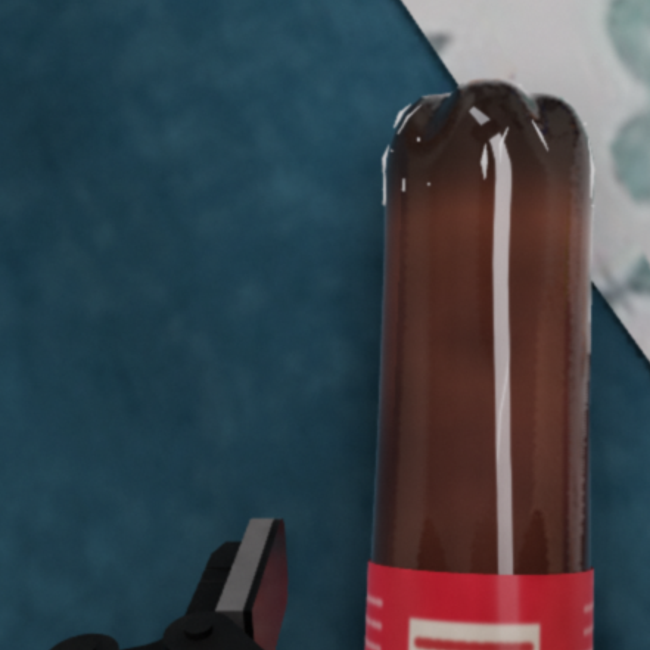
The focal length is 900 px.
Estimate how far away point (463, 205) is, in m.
0.222
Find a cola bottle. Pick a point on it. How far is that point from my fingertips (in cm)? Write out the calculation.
Where the fingertips would meet: at (475, 541), depth ≈ 20.6 cm
Cola bottle: at (479, 239), depth ≈ 22.0 cm
Forward = object depth - fingertip depth = 22.0 - 20.6 = 1.4 cm
Right of the fingertips ≈ 0.2 cm
Down from the fingertips ≈ -7.2 cm
Total distance = sqrt(forward^2 + right^2 + down^2) = sqrt(1.4^2 + 0.2^2 + (-7.2)^2) = 7.3 cm
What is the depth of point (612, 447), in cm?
27.1
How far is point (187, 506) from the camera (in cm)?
27.0
